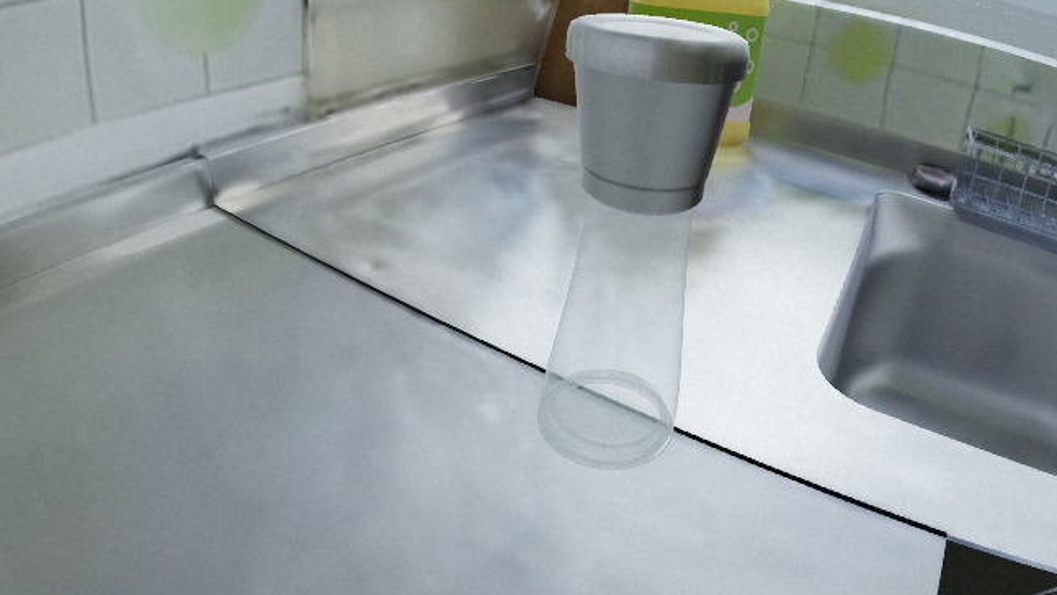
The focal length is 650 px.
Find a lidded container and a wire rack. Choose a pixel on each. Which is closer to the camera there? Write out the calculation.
Lidded container: at (621, 41), depth: about 19.2 cm
Wire rack: at (1056, 241), depth: about 47.4 cm
Compare the depths: 19.2 < 47.4
Closer to the camera: lidded container
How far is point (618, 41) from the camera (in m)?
0.19
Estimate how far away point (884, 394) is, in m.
0.58
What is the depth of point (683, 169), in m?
0.21
